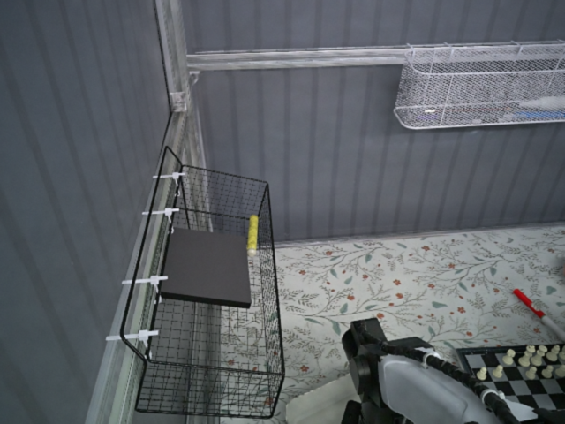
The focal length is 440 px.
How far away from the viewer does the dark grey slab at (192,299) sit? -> about 575 mm
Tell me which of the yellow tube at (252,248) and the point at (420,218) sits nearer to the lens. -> the yellow tube at (252,248)
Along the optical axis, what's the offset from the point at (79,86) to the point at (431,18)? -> about 457 mm
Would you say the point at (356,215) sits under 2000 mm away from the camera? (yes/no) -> yes
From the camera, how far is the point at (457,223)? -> about 1151 mm
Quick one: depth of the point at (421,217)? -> about 1131 mm
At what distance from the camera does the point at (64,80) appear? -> about 342 mm
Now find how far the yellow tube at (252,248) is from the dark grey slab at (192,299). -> about 137 mm
